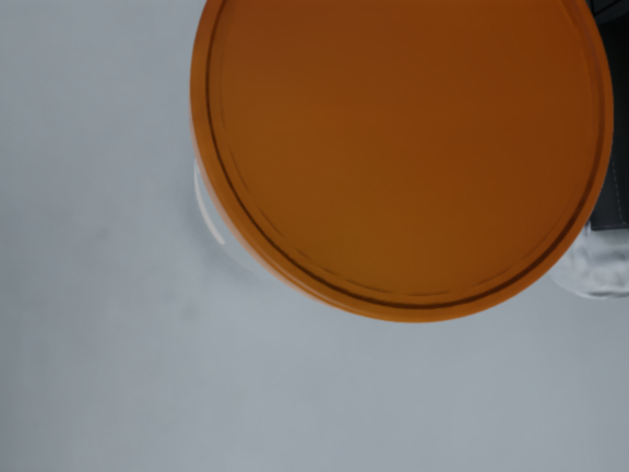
Operator: Range to the point at (157, 410)?
Robot: 18.6 centimetres
Operator: Tell me the distance from the viewpoint to the point at (605, 75).
Robot: 9.7 centimetres
Operator: depth of the point at (558, 26)
Robot: 9.6 centimetres
Operator: I need to know: is the point at (54, 116) nearer the camera than the point at (522, 39) is? Return a boolean.
Robot: false
